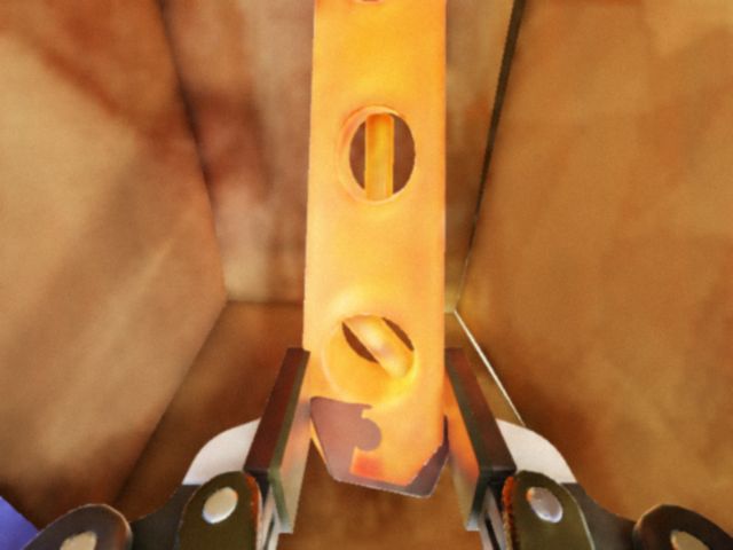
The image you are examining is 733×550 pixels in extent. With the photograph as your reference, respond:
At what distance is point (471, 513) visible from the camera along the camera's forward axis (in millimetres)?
62

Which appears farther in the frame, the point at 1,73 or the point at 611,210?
the point at 611,210

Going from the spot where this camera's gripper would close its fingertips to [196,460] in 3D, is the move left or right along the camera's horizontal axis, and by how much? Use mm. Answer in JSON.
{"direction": "left", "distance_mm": 37}

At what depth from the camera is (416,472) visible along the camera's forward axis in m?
0.079

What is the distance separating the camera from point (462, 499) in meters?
0.068

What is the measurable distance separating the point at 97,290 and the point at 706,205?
17.3 centimetres

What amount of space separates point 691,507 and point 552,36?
170 millimetres

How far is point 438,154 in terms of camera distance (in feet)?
0.272

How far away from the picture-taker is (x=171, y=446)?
11.9 centimetres

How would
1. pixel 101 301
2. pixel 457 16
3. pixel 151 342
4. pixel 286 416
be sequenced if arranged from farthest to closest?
pixel 457 16, pixel 151 342, pixel 101 301, pixel 286 416

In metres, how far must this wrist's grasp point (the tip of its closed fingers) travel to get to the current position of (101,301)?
0.092

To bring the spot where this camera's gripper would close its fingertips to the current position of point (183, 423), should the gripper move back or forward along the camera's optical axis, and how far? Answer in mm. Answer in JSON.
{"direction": "forward", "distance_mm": 32}

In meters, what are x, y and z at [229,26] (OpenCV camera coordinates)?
(-0.065, -0.117, 0.143)

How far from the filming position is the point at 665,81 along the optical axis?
8.3 cm

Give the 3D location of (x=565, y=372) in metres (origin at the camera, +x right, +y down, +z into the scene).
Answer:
(0.080, 0.039, 0.121)

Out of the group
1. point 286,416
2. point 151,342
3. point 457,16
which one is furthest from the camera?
point 457,16

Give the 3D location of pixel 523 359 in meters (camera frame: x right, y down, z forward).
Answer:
(0.077, 0.041, 0.147)

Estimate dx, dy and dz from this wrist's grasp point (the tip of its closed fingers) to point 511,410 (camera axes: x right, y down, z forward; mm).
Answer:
(69, 37, 53)

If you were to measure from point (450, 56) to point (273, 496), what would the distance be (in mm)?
188

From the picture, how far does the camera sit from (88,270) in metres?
0.094

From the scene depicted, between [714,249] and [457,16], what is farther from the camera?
[457,16]

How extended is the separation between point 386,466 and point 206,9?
0.200m

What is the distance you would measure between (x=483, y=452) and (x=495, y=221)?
0.142 metres

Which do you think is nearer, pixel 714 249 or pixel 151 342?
pixel 714 249

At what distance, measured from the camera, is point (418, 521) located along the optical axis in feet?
0.344

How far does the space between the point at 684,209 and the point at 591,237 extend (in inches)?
1.20

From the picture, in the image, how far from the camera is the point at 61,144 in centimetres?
8.9
